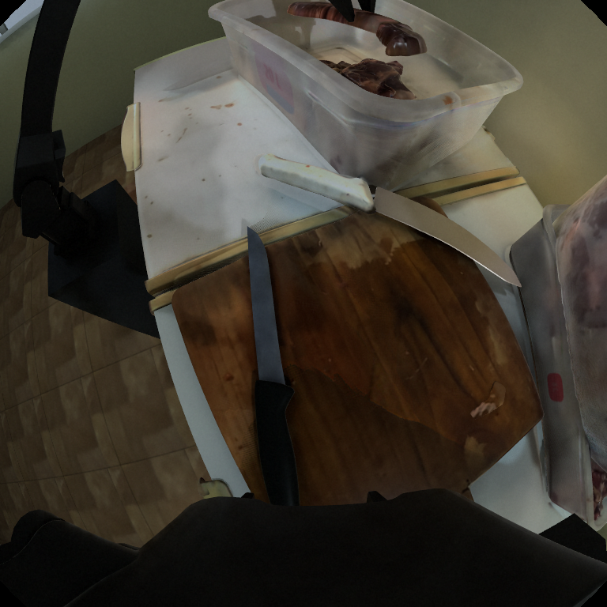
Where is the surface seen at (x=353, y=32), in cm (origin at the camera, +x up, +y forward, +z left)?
(60.6, 41.8, -11.2)

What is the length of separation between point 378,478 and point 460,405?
0.331 feet

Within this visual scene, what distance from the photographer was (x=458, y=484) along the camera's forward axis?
202 millimetres

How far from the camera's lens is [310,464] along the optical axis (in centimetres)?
21.4

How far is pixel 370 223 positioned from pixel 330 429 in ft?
0.651

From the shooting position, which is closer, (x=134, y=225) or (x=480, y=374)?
(x=480, y=374)

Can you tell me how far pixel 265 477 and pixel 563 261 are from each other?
32.2 cm

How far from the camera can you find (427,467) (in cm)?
20.9

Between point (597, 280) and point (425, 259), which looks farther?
point (425, 259)

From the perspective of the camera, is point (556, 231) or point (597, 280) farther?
point (556, 231)

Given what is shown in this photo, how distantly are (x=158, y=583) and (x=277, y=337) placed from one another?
226 mm

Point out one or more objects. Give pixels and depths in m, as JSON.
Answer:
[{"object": "small scrap", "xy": [493, 396], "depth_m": 0.223}, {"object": "black handled knife", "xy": [274, 409], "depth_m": 0.212}, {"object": "long red meat strip", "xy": [388, 33], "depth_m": 0.188}, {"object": "white handled large knife", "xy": [326, 183], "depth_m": 0.274}]

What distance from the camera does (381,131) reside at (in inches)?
8.52

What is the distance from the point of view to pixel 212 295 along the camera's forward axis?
25.4 cm

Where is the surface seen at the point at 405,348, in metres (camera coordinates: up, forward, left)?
(-0.040, 0.240, -0.092)

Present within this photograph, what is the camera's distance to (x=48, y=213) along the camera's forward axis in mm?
211

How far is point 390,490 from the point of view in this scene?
20.5cm

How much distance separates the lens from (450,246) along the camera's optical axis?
0.271 metres
